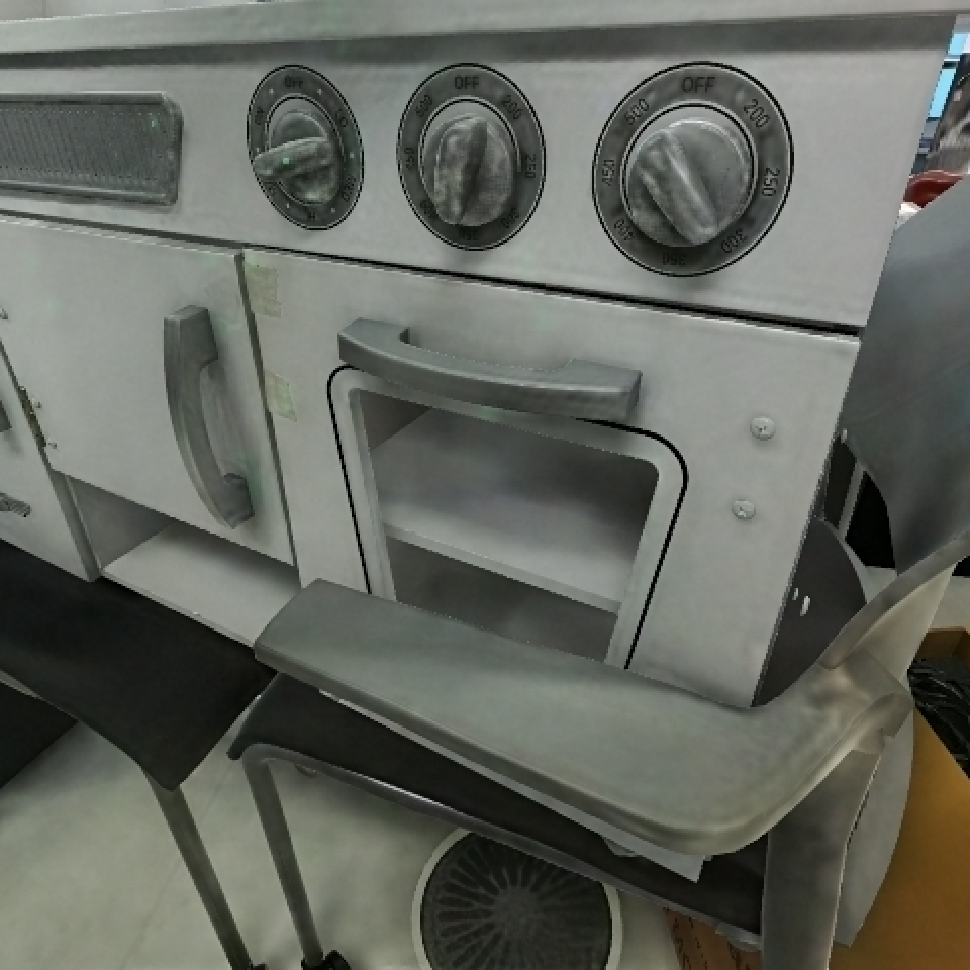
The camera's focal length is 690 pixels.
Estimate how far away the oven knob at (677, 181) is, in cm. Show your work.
Physical size ~ 3.4 cm
Endpoints: (628, 181), (749, 181)
Size in pixels = 749 - 628 = 121 px
Distance = focal length * physical size / size in pixels = 690 * 3.4 / 121 = 19.4 cm
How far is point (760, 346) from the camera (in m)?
0.218
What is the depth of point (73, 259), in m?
0.376
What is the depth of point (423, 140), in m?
0.244
